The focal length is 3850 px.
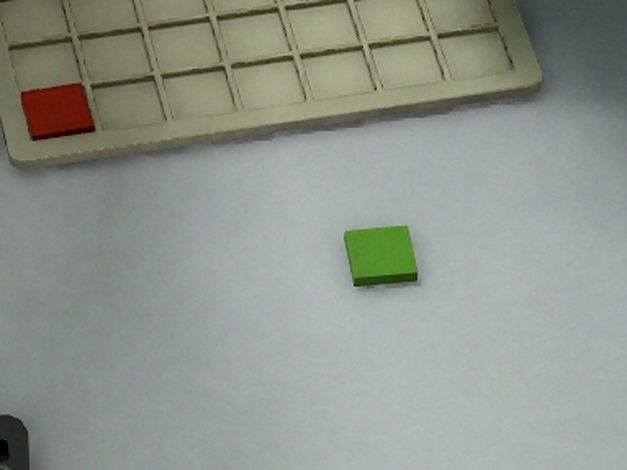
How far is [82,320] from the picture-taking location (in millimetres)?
1473

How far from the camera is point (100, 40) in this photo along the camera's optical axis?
5.154ft

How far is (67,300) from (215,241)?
0.211 ft

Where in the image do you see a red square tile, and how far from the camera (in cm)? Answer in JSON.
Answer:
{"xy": [58, 118], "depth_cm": 153.3}

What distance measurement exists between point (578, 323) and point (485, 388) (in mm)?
50

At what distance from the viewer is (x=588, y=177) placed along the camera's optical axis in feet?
5.026

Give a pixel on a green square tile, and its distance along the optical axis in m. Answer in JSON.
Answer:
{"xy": [365, 259], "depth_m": 1.491}

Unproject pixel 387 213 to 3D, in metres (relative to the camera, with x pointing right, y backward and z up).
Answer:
(0.029, -1.515, 0.008)

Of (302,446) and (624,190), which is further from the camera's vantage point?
(624,190)

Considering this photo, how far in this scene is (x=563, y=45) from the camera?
1.582 m

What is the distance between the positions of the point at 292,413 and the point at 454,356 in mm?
68

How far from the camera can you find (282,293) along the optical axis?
1.485 metres

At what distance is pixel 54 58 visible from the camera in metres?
1.563

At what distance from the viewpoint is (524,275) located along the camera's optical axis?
149.5 centimetres

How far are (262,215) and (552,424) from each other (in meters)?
0.151

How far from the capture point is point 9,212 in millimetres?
1510

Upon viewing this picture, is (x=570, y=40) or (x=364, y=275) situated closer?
(x=364, y=275)

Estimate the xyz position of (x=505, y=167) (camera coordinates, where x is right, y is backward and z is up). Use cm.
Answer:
(7.6, -153.4, 2.7)
